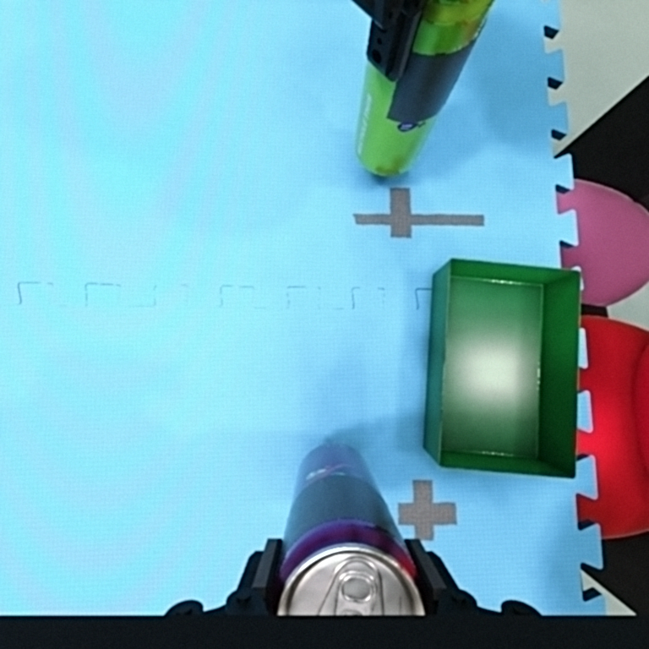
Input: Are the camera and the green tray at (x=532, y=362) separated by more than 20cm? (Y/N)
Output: Y
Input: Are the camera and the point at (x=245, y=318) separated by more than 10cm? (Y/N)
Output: Y
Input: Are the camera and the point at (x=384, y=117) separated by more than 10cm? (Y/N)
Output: Y
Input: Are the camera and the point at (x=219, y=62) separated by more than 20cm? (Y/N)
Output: Y
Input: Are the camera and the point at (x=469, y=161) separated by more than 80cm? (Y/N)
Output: N
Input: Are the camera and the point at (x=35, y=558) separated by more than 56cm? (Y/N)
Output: N
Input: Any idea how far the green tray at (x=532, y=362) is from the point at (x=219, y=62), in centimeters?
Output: Estimated: 41.4cm.
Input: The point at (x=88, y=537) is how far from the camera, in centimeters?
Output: Roughly 28.2cm.
